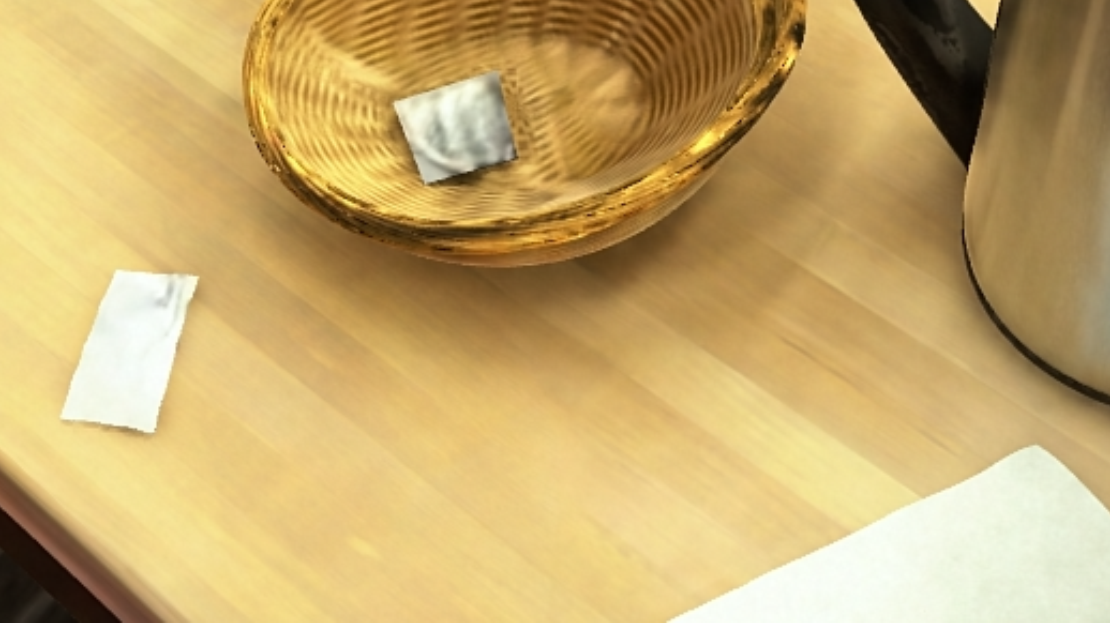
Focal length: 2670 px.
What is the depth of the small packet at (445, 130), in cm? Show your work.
True span ≈ 3.8 cm
Edges: (409, 141), (507, 114)
Span in pixels = √((507 − 409)² + (141 − 114)²) = 102 px
Distance from the camera = focal length × true span ÷ span in pixels = 2670 × 3.8 ÷ 102 = 99.5 cm
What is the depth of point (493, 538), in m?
0.897
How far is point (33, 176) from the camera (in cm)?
104.0
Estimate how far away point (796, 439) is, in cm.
91.3
